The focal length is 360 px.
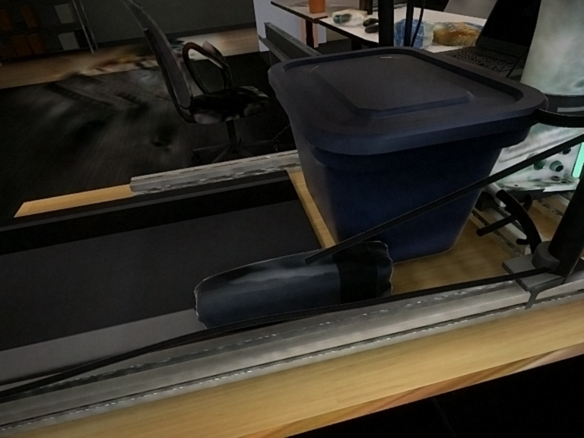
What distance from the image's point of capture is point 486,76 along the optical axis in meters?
0.484

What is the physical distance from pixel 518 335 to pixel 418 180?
0.220 m

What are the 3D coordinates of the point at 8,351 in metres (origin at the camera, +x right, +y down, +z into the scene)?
(-0.353, 0.165, 0.448)

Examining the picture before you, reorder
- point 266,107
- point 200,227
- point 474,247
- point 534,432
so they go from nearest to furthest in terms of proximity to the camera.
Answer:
point 474,247
point 200,227
point 534,432
point 266,107

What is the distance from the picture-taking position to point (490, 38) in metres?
1.358

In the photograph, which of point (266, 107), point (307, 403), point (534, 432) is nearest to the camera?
point (307, 403)

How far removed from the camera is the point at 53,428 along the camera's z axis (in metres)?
0.385

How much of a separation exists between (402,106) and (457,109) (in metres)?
0.062

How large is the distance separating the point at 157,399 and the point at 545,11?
28.06 inches

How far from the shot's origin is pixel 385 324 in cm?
41.3

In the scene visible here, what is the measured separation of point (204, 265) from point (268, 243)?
0.348 feet

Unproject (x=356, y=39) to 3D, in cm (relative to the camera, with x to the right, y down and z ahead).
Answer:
(35.0, -97.5, 195.8)

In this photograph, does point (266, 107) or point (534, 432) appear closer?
point (534, 432)

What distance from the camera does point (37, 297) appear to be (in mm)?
521

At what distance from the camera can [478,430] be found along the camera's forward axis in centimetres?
101.5

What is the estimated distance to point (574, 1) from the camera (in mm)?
460

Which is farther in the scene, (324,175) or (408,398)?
(324,175)

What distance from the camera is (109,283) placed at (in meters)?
0.534

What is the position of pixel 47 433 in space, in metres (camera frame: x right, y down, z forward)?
(-0.259, 0.228, 0.381)

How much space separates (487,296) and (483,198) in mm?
200

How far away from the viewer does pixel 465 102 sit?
1.415 ft

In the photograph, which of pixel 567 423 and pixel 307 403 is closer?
pixel 307 403

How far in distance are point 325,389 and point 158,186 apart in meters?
0.542
